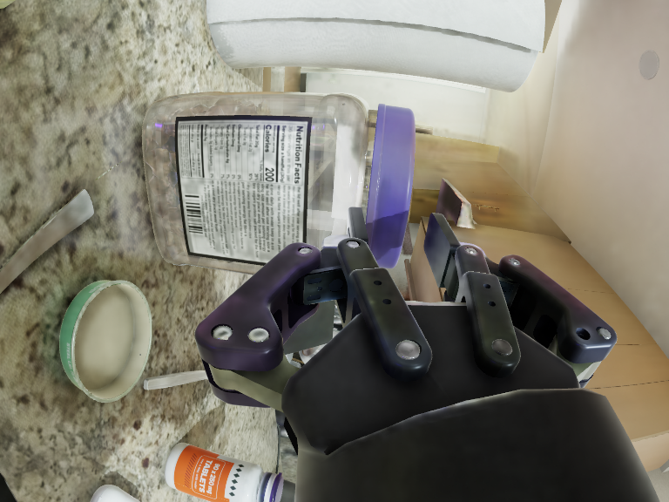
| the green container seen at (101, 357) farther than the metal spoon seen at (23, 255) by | 0.059 meters. |
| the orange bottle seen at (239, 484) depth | 0.227 meters. |
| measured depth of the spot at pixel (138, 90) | 0.168 meters. |
